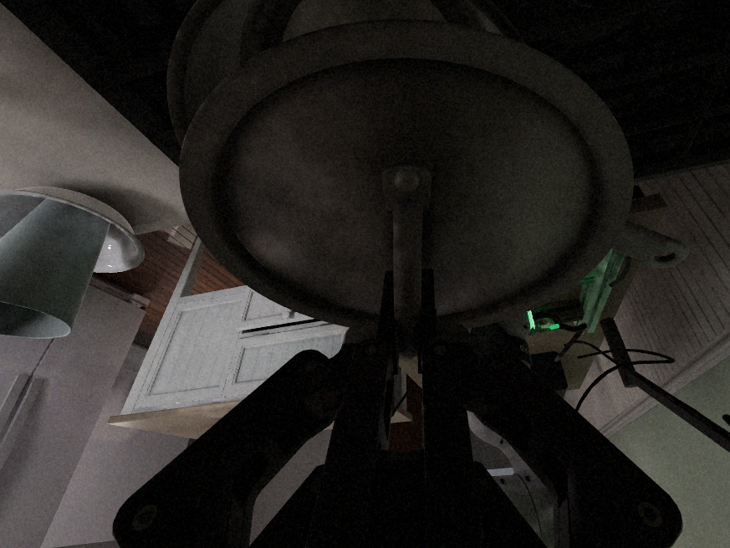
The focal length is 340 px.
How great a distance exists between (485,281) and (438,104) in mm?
98

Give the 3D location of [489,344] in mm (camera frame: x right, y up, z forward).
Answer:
(192, -103, 490)

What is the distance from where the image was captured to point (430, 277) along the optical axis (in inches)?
5.62

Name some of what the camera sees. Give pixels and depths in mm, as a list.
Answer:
- grey-green cup (55, 236): 387 mm
- round lid (288, 146): 126 mm

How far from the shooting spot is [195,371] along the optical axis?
4.848 ft

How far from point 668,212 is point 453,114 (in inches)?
45.36

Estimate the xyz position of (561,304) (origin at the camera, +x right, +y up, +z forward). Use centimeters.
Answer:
(44.1, -6.5, 69.3)

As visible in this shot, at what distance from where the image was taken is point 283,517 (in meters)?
0.089

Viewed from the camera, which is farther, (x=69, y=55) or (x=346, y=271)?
(x=69, y=55)

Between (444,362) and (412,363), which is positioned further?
(412,363)

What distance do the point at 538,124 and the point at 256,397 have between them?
126mm

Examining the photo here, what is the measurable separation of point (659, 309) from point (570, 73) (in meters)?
1.324

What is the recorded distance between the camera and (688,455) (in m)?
0.989

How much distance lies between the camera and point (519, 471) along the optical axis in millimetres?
447

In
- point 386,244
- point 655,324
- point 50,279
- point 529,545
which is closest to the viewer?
point 529,545

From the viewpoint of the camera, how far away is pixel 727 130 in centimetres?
27.7

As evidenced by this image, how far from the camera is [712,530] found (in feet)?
3.064

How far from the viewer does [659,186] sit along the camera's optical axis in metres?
0.873
